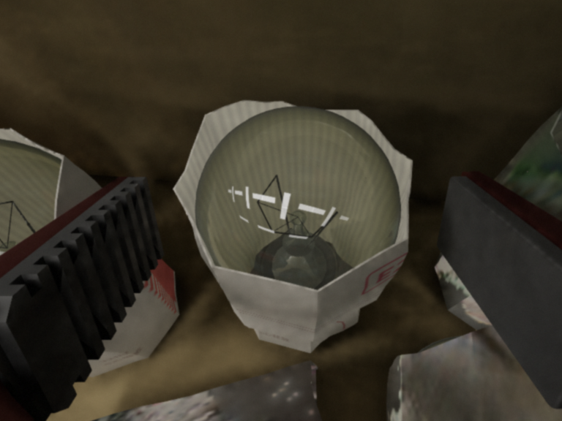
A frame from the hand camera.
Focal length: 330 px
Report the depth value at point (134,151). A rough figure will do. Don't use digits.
fifteen centimetres
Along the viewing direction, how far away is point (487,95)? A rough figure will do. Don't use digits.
ten centimetres
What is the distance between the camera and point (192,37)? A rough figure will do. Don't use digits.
ten centimetres
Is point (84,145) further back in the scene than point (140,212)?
yes
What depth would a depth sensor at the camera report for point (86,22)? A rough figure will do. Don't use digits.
ten centimetres
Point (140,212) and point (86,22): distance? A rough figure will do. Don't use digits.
seven centimetres
